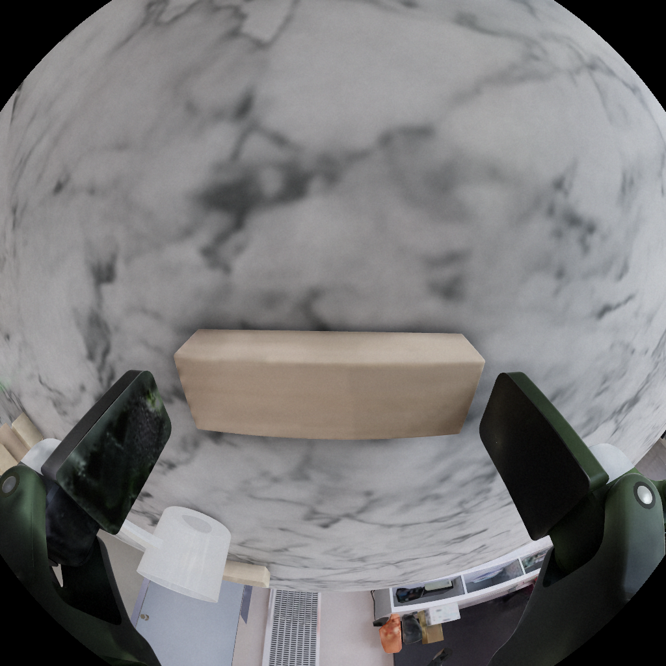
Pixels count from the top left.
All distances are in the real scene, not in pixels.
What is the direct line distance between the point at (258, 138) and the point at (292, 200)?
The point at (292, 200) lies at a distance from the point at (258, 138) of about 18mm.

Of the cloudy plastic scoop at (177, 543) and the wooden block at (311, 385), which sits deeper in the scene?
Given the cloudy plastic scoop at (177, 543) and the wooden block at (311, 385), the farther one from the lens is the cloudy plastic scoop.

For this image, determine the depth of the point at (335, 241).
The picture puts the point at (335, 241) at a depth of 63mm.

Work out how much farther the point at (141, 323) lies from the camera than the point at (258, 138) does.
The additional distance from the camera to the point at (141, 323), beyond the point at (258, 138), is 20mm.

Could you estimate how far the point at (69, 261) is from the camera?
The picture puts the point at (69, 261) at a depth of 62mm.

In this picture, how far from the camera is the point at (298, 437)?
The range from the camera to the point at (298, 437) is 68mm.

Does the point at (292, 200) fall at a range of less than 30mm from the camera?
No

